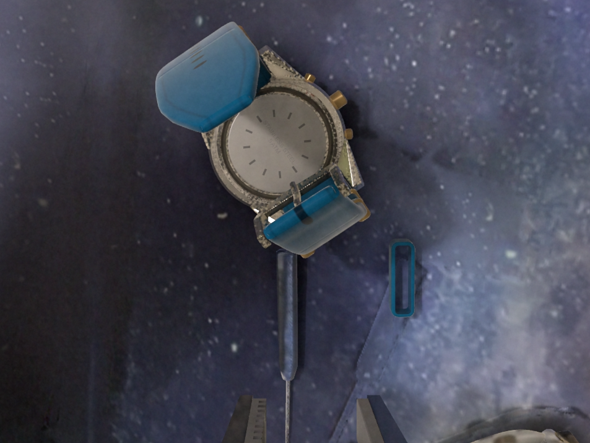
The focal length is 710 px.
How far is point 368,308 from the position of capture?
0.969 feet

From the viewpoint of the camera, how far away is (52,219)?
0.951ft

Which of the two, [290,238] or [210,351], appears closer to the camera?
[290,238]

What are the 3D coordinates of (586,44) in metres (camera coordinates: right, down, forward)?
(0.114, -0.069, 0.279)

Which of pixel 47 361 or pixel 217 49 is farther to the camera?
pixel 47 361

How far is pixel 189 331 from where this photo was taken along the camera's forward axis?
0.974 feet

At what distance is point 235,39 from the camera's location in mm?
164

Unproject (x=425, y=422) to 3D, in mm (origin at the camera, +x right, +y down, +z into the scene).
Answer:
(55, 85, 303)

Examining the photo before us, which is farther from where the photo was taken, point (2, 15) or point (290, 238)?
point (2, 15)

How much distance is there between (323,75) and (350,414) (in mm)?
141

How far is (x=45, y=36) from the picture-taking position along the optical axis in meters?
0.279

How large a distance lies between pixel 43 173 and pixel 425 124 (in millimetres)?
154

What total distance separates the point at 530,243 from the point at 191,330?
144 mm

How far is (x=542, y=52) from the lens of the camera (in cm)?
27.9

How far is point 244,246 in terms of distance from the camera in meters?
0.291

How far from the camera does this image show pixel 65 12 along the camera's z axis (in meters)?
0.277

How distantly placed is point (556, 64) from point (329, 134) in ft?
0.311
